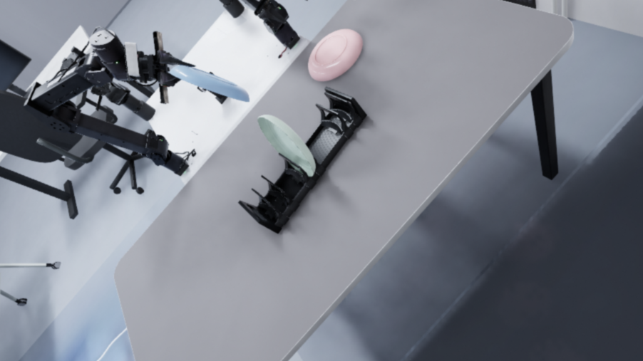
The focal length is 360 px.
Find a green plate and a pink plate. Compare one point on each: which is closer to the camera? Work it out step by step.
Green plate: at (292, 150), depth ≈ 98.3 cm
Pink plate: at (321, 58), depth ≈ 113.7 cm
Comparison: 98.3 < 113.7
Closer: green plate
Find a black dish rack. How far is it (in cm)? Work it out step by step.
Pixel: (336, 124)
Edges: (256, 220), (351, 96)
Span in the image = √((351 - 256)² + (220 - 96)²) = 156 px
Real span ≈ 41.1 cm
Distance = focal length · real span / span in the image = 360 · 41.1 / 156 = 94.8 cm
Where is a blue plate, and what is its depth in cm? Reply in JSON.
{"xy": [207, 82], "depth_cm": 83.7}
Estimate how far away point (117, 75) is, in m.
0.91
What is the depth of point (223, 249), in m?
1.04
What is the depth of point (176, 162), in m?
1.27
